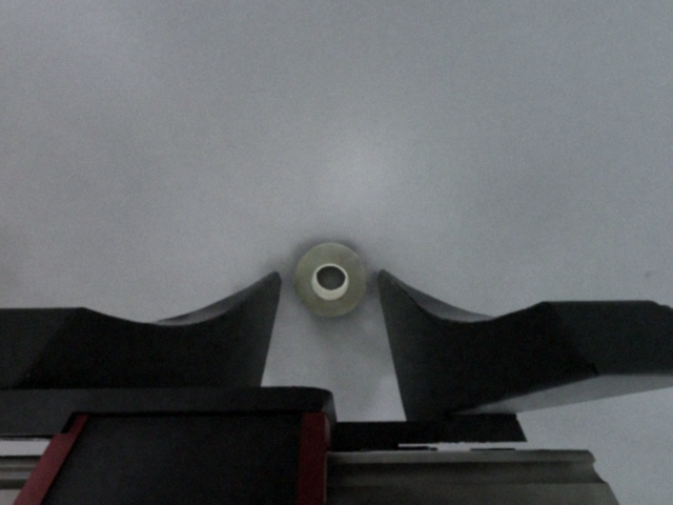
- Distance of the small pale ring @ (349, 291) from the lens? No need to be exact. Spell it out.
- Six inches.
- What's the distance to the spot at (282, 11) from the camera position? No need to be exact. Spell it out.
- Six inches.
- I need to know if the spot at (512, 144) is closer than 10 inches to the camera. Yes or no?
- Yes.
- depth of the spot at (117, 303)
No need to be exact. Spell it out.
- Seven inches.
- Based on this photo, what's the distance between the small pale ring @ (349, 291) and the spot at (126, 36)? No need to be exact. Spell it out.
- Nine inches.
